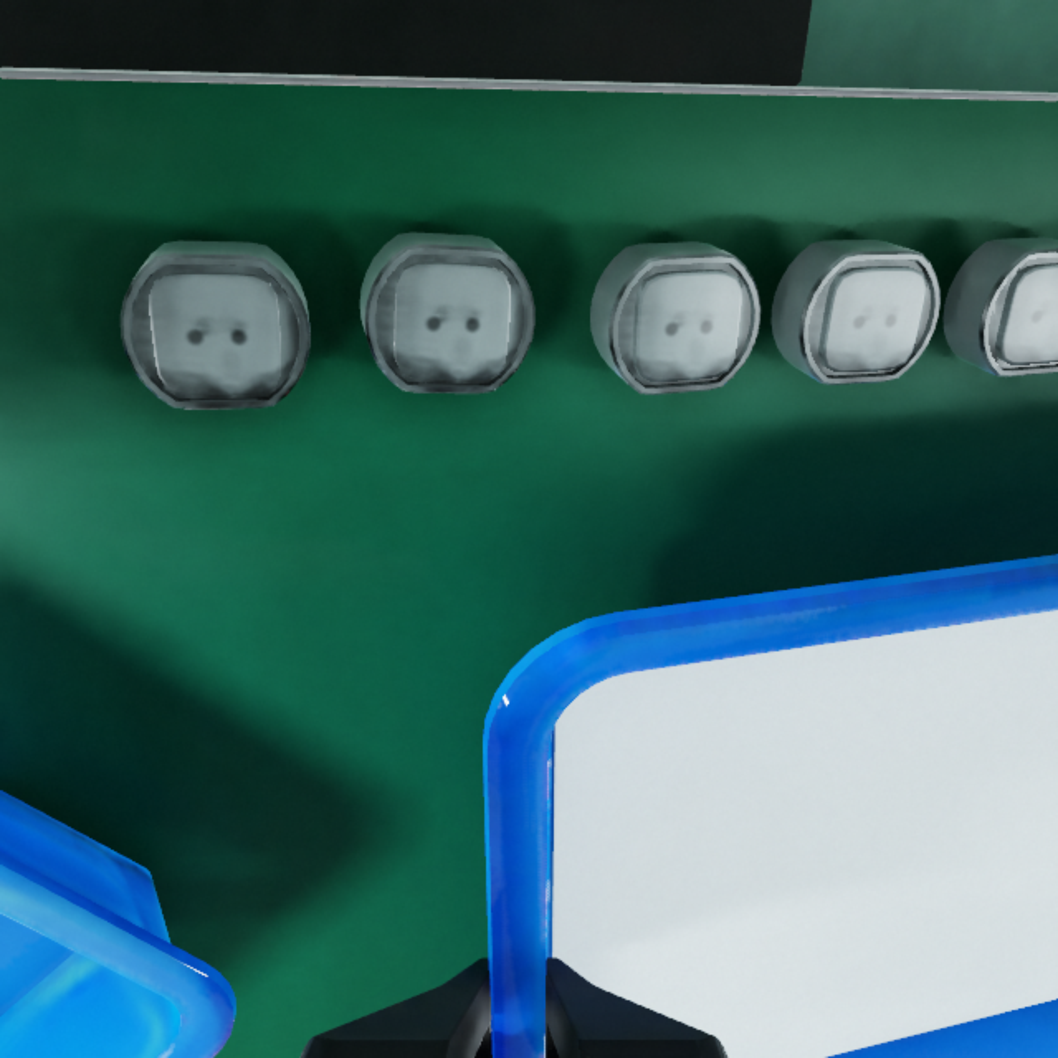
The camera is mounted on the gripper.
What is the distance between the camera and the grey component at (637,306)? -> 6.2 in
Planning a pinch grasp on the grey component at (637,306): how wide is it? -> 1.2 in
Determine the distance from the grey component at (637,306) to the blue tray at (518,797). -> 3.3 in
